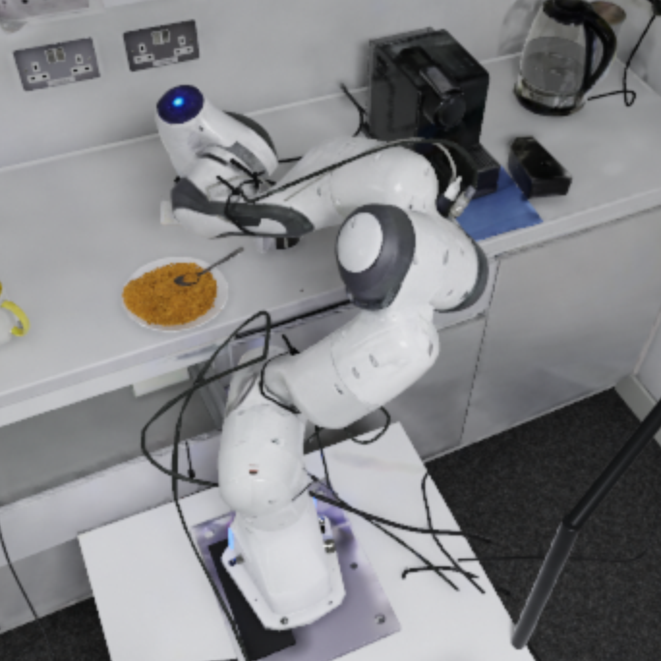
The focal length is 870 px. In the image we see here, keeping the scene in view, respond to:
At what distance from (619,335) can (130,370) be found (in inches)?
52.30

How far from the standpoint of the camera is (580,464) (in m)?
2.47

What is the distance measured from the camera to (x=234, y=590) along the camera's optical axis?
1.40m

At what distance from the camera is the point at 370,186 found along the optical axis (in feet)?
3.50

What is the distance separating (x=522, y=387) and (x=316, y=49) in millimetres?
985

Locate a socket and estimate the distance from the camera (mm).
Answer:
[68, 70], 1798 mm

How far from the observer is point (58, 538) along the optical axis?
1544 millimetres

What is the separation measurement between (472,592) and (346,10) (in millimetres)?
1267

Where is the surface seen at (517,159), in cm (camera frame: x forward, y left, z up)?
(186.3, -40.2, 36.4)

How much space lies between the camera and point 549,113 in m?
2.06

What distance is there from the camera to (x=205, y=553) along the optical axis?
1.46 meters

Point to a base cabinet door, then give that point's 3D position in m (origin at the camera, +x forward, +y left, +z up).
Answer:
[565,308], at (2.087, -0.574, 0.053)

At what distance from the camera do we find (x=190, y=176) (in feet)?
4.20

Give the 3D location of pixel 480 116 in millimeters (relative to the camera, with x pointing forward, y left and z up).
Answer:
(1813, -313, 439)

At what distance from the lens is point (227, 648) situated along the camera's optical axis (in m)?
1.36

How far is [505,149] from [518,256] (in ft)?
0.92
